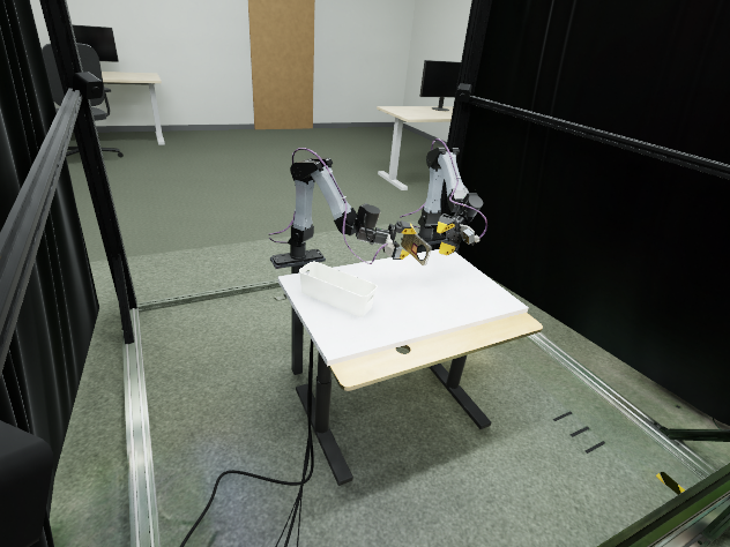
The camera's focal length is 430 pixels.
does the long white plastic bin near x=335, y=283 sit closer to the lens than the spot at x=518, y=226 does
(Y/N)
Answer:
Y
Depth estimate for the spot at x=27, y=403, please. (in metres) No need to be exact. Number only.
Answer:
1.1
From this vantage point, how far off is the spot at x=472, y=516? (in metres) No need to be exact. Number only.
Answer:
1.5
